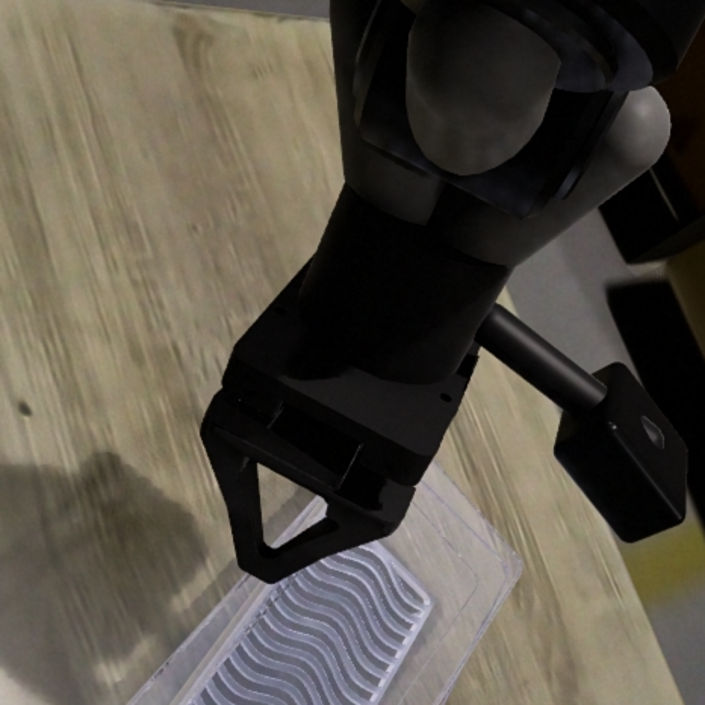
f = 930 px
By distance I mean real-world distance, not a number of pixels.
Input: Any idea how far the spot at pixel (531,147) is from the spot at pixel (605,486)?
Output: 0.122 meters
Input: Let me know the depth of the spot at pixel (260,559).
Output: 0.325 meters
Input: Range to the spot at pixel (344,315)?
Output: 0.272 meters
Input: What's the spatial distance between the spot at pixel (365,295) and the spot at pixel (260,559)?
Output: 0.112 meters
